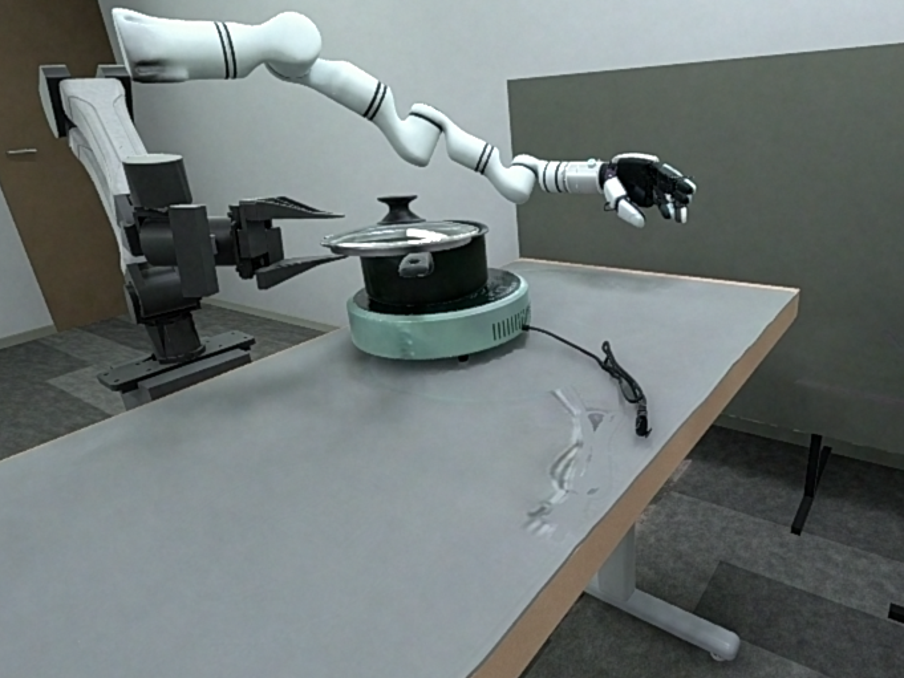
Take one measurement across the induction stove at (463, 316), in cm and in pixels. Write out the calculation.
Real size: about 24.6 cm
Opposite edges: (351, 333), (529, 307)
Size in pixels = sqrt((529 - 351)^2 + (333 - 307)^2) = 180 px
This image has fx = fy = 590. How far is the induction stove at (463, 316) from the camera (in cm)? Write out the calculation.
Depth = focal length * real size / size in pixels = 590 * 24.6 / 180 = 80.6 cm
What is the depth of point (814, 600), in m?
1.357
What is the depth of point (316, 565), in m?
0.453
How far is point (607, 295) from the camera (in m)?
1.039
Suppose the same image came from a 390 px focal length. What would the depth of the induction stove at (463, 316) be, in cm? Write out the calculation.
Depth = focal length * real size / size in pixels = 390 * 24.6 / 180 = 53.3 cm
